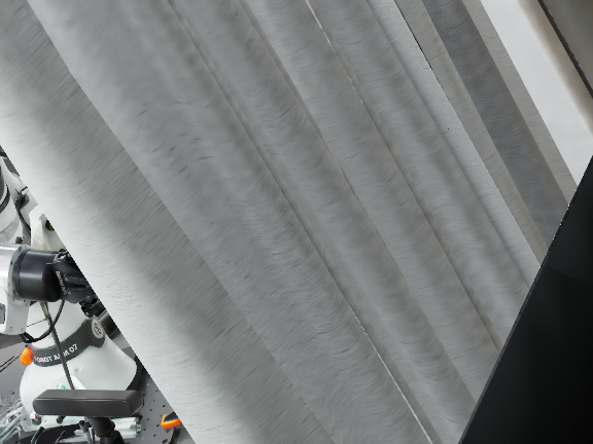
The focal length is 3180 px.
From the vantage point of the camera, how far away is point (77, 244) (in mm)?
4358

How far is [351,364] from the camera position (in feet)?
15.809

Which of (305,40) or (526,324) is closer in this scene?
(526,324)

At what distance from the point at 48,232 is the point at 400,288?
0.650m

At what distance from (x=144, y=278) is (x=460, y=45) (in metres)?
1.124

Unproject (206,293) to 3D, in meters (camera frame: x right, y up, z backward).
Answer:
(-0.125, -0.099, -4.422)

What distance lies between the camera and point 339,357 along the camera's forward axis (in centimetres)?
481.3

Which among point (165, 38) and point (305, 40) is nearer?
point (165, 38)

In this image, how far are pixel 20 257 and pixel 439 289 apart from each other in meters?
0.916

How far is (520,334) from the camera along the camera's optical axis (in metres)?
3.177

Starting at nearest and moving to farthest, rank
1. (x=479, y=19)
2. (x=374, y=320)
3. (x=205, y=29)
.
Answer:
(x=205, y=29) < (x=374, y=320) < (x=479, y=19)

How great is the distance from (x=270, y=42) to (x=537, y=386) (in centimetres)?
170.2

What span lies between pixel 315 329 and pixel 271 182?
26.6 centimetres

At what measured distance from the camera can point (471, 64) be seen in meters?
5.331

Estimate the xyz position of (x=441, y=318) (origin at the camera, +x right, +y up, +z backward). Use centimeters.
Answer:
(23.8, -15.8, -523.1)

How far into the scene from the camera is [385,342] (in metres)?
5.054

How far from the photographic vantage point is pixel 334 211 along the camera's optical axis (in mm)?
4871

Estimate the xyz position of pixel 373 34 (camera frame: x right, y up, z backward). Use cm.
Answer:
(12.3, 30.1, -509.8)

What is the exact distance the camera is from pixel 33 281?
14.821 feet

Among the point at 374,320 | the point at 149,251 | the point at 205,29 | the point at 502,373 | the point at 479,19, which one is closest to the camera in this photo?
the point at 502,373

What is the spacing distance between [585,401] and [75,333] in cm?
214.6

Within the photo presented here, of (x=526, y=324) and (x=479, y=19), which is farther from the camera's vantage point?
(x=479, y=19)

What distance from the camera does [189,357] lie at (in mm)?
4434
